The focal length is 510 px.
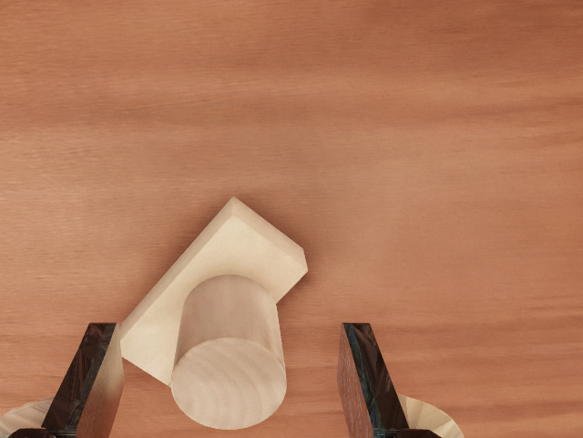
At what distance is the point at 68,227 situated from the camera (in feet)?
0.511

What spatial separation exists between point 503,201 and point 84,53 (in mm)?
132

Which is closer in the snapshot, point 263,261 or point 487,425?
point 263,261

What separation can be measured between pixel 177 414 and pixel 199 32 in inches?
5.29

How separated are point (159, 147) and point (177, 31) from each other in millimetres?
34

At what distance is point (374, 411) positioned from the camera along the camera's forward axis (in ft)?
0.364

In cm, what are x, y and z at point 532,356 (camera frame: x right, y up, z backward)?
(8.3, -4.7, -19.2)

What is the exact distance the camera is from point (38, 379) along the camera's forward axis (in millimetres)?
178

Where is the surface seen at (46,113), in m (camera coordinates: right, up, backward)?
(-0.071, 0.030, -0.140)

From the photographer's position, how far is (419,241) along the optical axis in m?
0.169

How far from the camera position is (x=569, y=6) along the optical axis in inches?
5.64

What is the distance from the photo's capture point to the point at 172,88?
141mm

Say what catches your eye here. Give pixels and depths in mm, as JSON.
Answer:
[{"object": "medium cylinder", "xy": [241, 370], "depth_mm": 128}, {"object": "wooden block", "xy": [242, 236], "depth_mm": 146}]

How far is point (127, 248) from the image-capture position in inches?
6.32

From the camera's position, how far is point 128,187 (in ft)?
0.499

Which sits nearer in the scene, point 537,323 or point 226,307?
point 226,307

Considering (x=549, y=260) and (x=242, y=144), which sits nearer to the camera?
(x=242, y=144)

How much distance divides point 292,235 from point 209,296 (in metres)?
0.036
